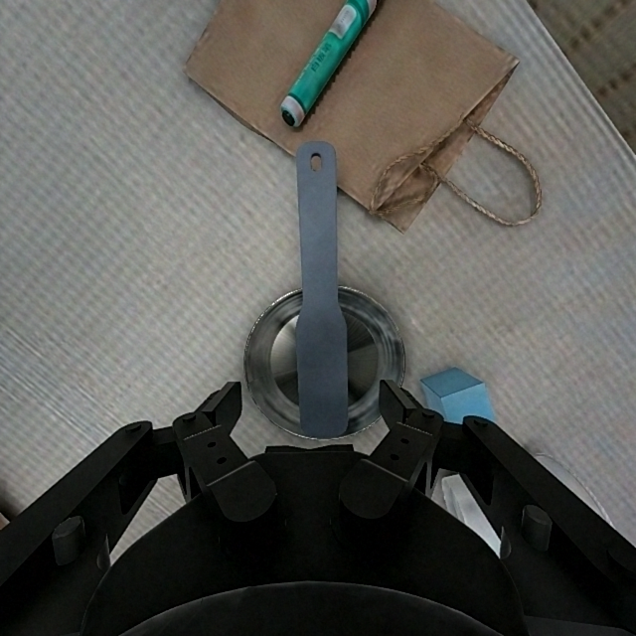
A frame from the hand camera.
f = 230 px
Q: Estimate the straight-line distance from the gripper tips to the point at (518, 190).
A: About 23.3 centimeters.
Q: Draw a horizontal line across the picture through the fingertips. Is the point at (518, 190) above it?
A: Yes.
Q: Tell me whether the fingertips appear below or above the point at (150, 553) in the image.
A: Above.
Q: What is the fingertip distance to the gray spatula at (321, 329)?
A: About 4.4 centimeters.
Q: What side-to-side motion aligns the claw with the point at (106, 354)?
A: Left 18.0 centimeters.
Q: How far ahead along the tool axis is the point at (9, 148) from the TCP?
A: About 5.9 centimeters.
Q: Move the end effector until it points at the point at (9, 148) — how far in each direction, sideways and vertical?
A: Left 23.5 centimeters / up 17.4 centimeters.
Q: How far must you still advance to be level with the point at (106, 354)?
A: About 5.9 centimeters.
